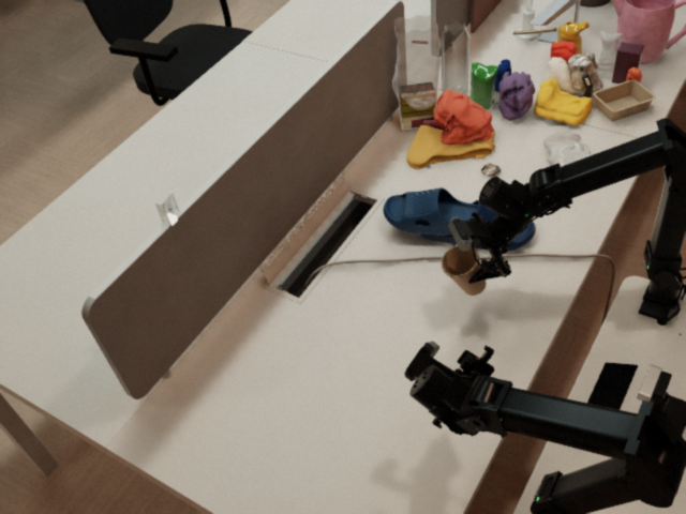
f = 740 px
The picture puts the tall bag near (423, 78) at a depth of 201 cm.
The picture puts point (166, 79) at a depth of 297 cm.
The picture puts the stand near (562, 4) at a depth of 222 cm.
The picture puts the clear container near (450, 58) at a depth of 209 cm.
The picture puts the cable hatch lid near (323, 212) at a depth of 190 cm.
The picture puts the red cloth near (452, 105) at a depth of 198 cm.
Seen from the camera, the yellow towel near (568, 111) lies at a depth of 205 cm.
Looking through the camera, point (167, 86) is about 293 cm away.
